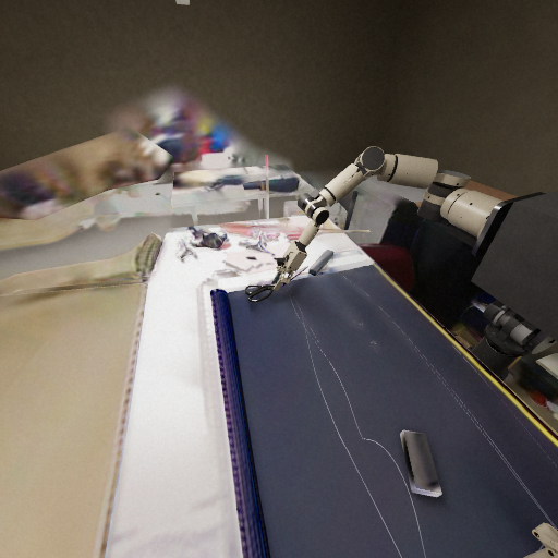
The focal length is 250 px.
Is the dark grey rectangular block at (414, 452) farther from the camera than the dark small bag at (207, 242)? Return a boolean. False
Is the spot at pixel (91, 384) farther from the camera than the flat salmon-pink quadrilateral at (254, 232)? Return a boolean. False
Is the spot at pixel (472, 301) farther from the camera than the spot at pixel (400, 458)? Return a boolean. True
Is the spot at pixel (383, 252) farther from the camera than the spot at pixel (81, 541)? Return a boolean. True
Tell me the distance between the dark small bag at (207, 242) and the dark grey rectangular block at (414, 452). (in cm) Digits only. 116.3
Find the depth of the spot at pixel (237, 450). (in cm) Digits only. 56.1
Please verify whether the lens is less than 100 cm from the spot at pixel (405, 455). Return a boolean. True
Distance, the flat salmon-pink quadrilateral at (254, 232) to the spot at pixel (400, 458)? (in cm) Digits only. 115.3
